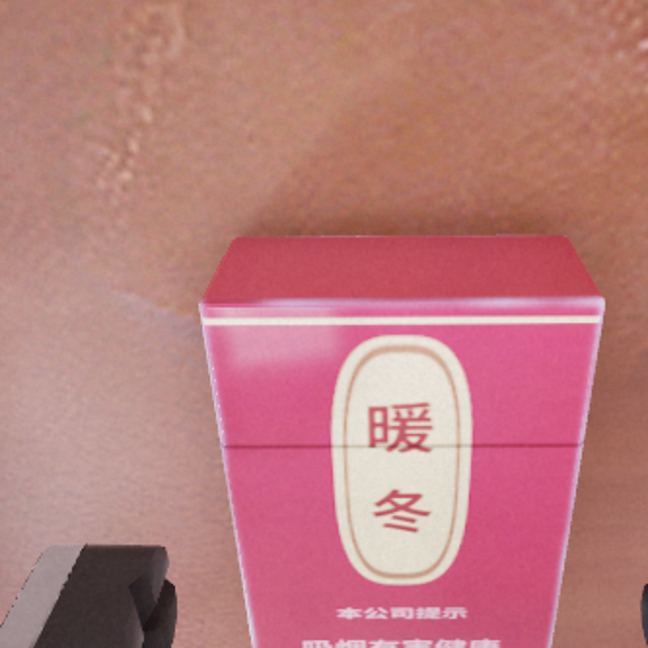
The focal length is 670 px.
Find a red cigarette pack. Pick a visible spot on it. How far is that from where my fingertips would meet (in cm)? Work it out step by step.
Where the fingertips would meet: at (409, 567), depth: about 9.4 cm
Red cigarette pack: at (442, 403), depth: about 9.8 cm
Ahead = object depth - fingertip depth = 9.8 - 9.4 = 0.4 cm
Right of the fingertips: about 0.5 cm
Down from the fingertips: about -2.2 cm
Distance = sqrt(ahead^2 + right^2 + down^2) = sqrt(0.4^2 + 0.5^2 + (-2.2)^2) = 2.3 cm
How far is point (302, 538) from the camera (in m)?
0.110
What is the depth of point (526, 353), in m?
0.094
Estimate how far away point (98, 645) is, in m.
0.075
